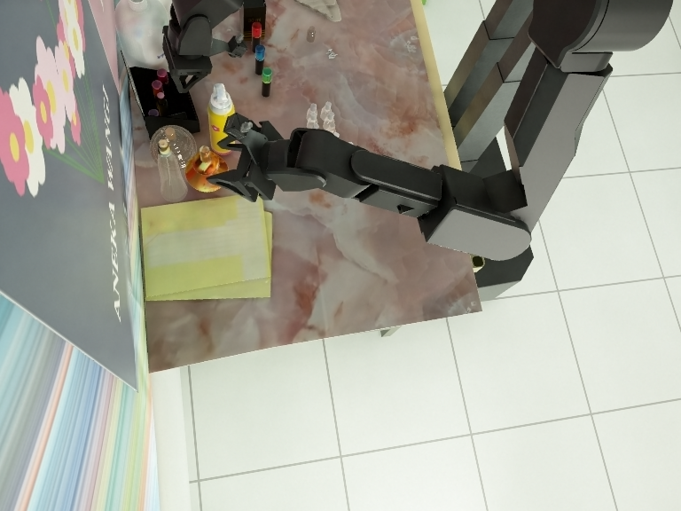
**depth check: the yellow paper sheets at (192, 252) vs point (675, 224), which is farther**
point (675, 224)

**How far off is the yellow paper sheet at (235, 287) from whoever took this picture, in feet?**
3.8

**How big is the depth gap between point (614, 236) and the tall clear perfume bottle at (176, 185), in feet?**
3.3

